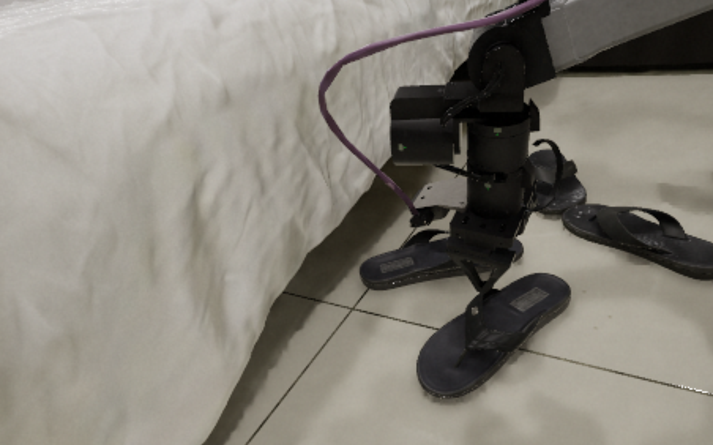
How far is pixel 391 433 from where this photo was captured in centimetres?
59.6

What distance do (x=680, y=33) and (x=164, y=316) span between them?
5.127ft

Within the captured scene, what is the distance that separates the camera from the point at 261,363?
0.743m

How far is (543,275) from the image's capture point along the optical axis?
76.0 centimetres

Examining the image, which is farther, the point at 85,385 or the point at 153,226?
the point at 153,226

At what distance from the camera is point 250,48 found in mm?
627

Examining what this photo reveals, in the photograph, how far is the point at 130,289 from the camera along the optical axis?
479 millimetres

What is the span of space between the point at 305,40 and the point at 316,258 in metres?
0.413

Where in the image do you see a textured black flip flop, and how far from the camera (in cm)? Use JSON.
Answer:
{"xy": [603, 221], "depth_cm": 80.9}

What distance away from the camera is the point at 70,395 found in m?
0.436

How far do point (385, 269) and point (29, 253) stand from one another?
55.1 centimetres

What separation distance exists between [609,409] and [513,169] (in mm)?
327

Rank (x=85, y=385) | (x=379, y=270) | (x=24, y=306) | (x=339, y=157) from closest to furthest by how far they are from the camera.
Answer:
(x=24, y=306) < (x=85, y=385) < (x=339, y=157) < (x=379, y=270)

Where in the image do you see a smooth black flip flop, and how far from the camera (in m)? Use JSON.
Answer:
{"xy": [527, 299], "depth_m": 0.725}

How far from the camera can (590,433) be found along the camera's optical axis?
54.5 centimetres

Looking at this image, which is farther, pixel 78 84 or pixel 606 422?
pixel 606 422

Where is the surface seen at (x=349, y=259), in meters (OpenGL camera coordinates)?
(-0.012, -0.071, -0.936)

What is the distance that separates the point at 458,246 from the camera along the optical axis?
0.499 m

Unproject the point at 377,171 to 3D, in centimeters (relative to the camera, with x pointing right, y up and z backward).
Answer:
(2.3, 5.2, -51.4)
